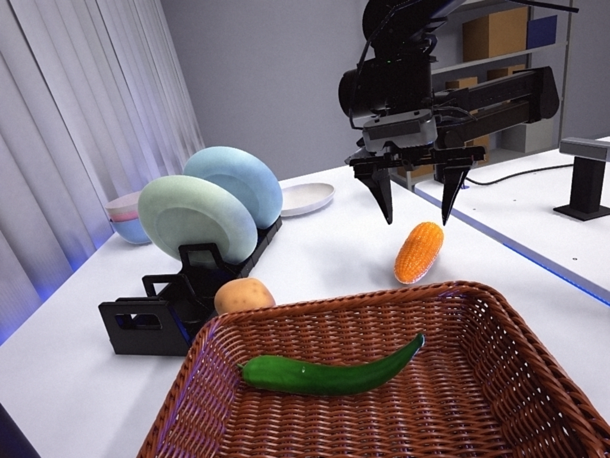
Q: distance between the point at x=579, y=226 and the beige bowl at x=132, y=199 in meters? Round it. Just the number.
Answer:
0.95
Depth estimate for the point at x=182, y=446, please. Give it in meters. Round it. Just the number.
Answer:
0.26
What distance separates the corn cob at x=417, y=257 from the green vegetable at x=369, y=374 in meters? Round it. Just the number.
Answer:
0.21
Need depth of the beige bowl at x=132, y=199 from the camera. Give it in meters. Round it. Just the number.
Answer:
0.89
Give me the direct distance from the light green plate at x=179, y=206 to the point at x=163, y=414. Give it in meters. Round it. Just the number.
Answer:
0.30
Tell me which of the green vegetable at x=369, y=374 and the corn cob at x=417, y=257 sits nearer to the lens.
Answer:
green vegetable
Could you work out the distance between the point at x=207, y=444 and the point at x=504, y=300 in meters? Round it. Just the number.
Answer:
0.28
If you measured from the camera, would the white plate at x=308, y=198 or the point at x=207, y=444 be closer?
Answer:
point at x=207, y=444
